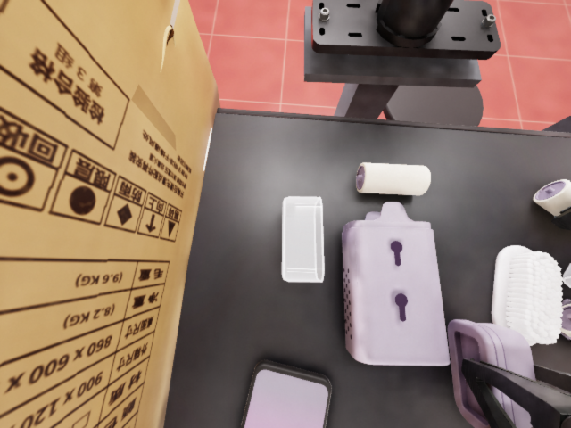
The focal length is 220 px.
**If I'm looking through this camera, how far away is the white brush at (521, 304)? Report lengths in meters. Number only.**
0.195

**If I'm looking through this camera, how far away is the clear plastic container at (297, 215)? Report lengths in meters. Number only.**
0.186

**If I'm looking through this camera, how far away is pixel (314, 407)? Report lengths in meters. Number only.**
0.184

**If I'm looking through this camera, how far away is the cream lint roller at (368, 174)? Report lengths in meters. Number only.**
0.209

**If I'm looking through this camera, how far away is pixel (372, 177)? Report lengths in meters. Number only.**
0.209

